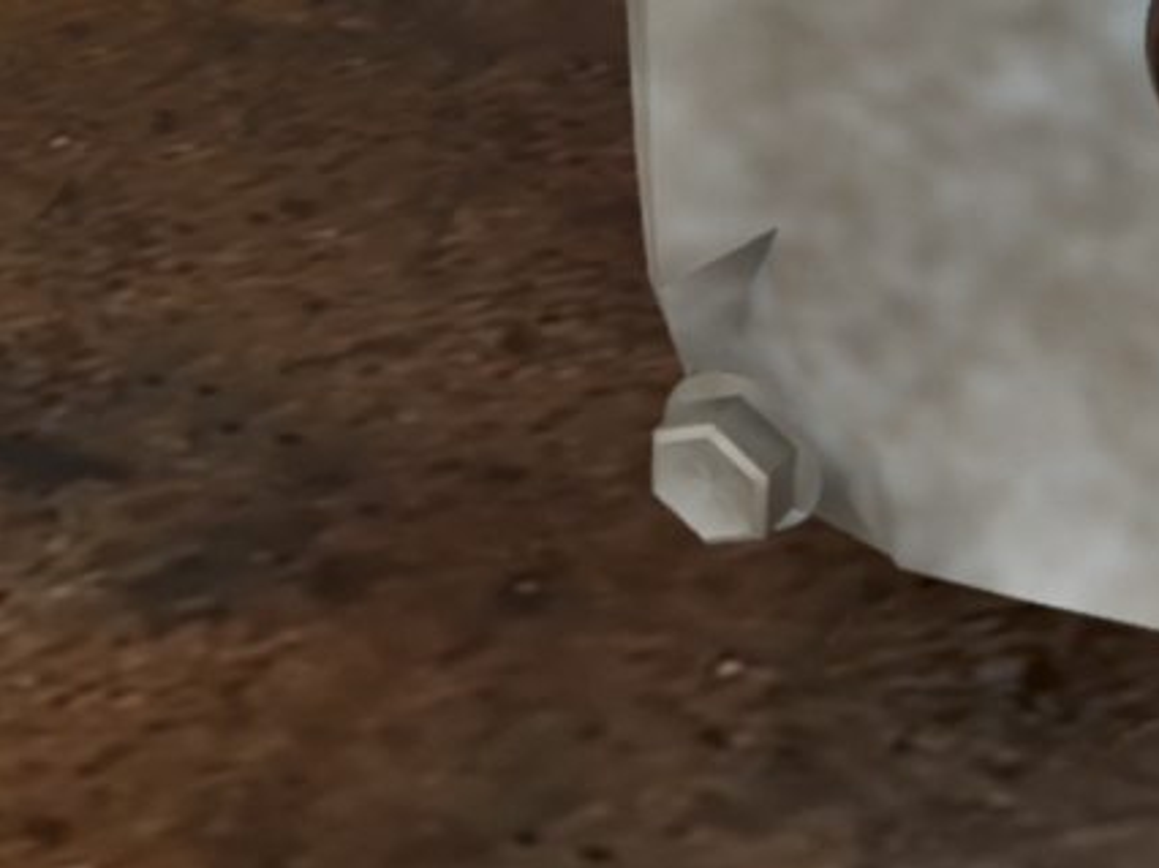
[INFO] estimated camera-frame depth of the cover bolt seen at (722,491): 314 mm
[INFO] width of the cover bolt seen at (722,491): 15 mm
